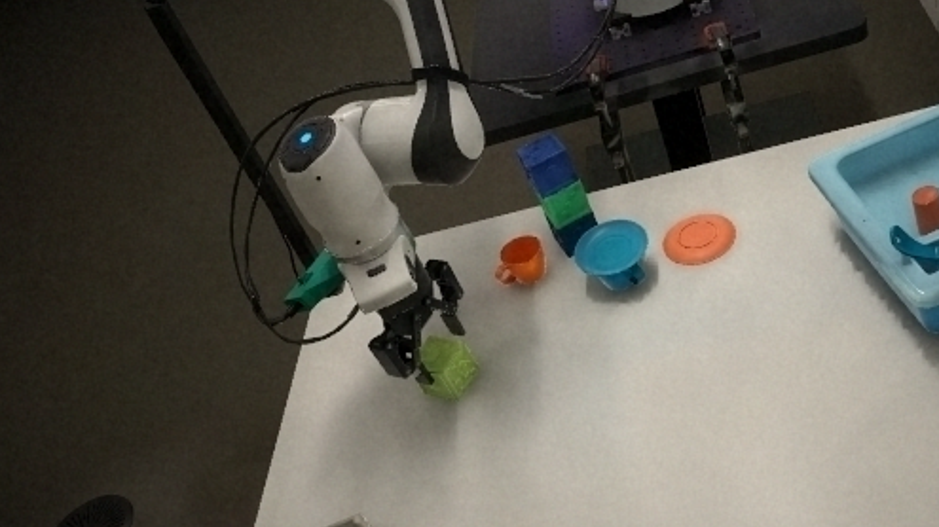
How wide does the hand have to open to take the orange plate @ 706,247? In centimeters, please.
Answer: Around 9cm.
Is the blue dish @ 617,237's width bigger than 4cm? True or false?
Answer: True.
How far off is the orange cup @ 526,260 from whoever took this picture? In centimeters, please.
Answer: Around 138cm.
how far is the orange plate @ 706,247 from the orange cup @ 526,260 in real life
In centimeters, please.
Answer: Around 25cm.
